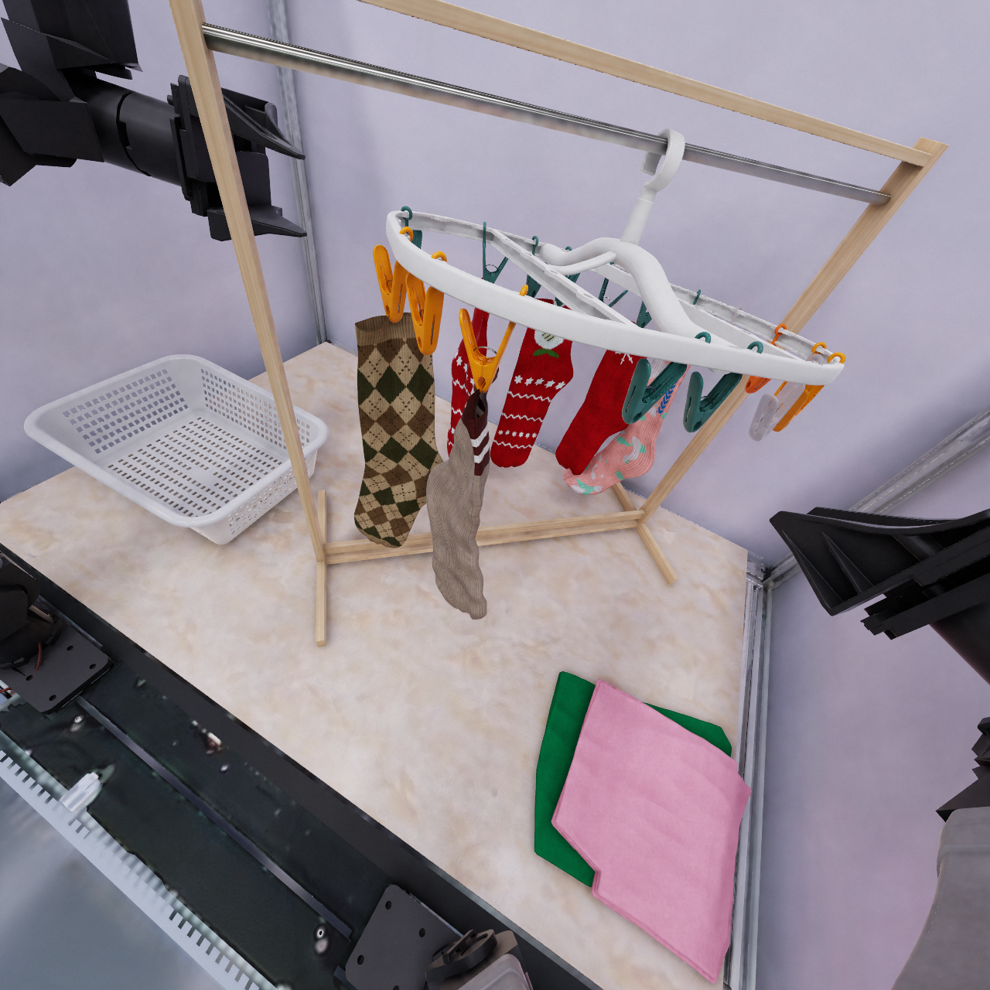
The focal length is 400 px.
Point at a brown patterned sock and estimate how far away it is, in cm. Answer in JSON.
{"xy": [397, 359], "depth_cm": 36.1}
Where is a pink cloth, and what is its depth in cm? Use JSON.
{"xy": [653, 803], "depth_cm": 49.2}
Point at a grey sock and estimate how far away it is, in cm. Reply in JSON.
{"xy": [459, 554], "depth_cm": 38.8}
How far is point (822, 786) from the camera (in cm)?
51.1
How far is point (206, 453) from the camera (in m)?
0.727
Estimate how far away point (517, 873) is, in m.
0.445
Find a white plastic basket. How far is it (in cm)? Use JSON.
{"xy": [54, 425], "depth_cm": 60.4}
